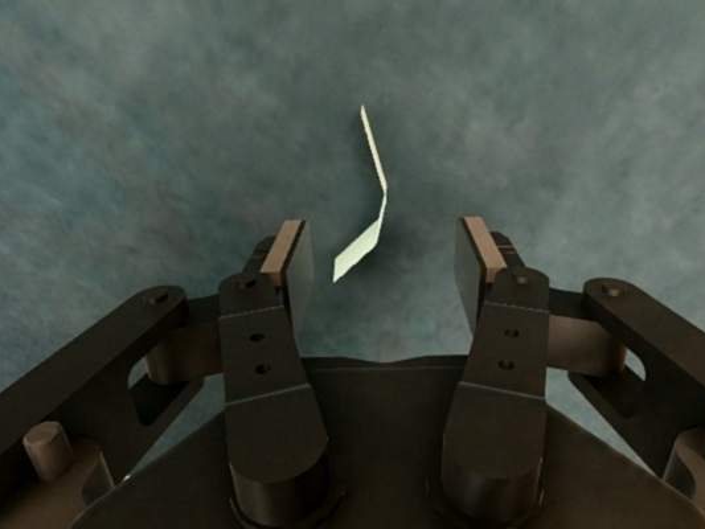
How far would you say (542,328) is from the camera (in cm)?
8.4

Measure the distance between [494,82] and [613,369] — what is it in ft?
0.38

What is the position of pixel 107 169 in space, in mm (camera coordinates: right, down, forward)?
(-98, -38, 205)

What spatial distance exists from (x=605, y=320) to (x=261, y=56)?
0.480 ft

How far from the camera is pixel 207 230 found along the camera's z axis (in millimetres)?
216

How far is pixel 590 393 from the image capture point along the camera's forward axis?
107mm

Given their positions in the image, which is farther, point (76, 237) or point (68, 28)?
point (76, 237)

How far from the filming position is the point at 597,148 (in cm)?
19.0

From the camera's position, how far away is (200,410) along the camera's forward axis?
268 mm

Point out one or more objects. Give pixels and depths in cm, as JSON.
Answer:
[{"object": "strip", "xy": [341, 266], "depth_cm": 20.7}]

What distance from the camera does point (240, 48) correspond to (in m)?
0.18

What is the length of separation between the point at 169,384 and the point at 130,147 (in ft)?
0.40

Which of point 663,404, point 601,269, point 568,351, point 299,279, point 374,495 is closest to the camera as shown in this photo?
point 374,495

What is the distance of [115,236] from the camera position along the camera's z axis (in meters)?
0.22

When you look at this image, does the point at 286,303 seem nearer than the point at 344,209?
Yes

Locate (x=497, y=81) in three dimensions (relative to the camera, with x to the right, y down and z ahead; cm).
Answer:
(5.4, -6.8, 18.0)

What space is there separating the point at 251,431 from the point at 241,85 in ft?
0.50

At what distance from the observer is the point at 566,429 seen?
7.1 centimetres
